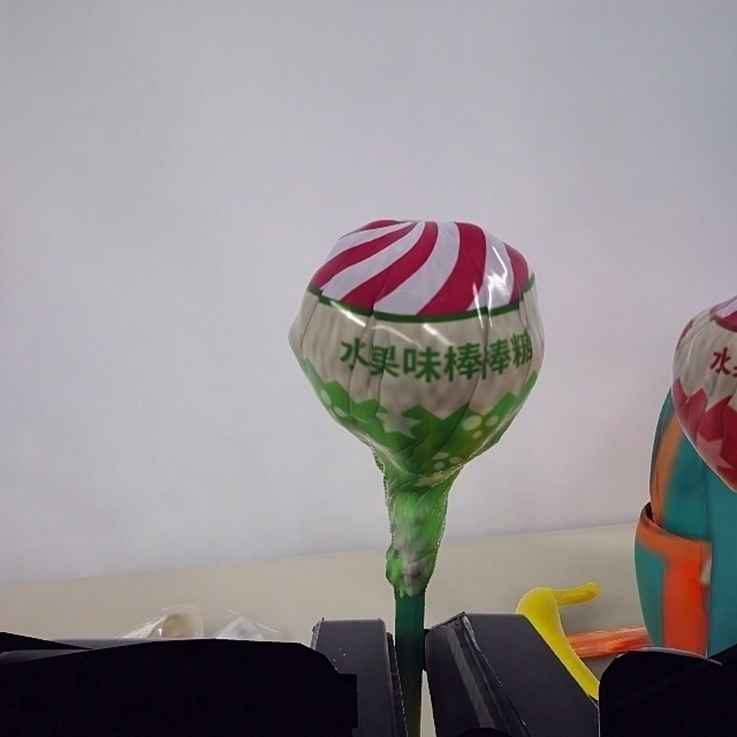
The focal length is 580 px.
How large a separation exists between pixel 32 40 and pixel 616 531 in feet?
2.46

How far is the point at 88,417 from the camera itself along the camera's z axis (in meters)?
0.60

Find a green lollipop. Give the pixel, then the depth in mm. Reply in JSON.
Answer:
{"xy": [387, 367], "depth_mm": 53}

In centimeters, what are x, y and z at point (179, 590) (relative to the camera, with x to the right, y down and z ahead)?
(-19.1, 22.4, 58.4)

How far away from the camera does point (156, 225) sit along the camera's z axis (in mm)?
568

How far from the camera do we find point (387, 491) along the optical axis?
0.227ft

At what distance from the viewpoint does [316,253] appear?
0.58 meters

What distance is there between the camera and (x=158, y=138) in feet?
1.82

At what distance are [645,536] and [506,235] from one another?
32.0 centimetres

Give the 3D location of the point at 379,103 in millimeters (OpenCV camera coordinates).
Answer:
(10, -253, 552)

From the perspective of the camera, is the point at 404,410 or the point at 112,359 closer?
the point at 404,410

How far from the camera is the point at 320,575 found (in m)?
0.58

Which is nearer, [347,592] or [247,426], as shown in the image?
[347,592]

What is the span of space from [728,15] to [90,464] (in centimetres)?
76.7

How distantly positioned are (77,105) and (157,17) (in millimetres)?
110

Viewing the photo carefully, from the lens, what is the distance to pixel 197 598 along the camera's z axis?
0.57 m

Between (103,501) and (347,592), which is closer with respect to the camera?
(347,592)

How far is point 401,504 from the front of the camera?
0.221 ft
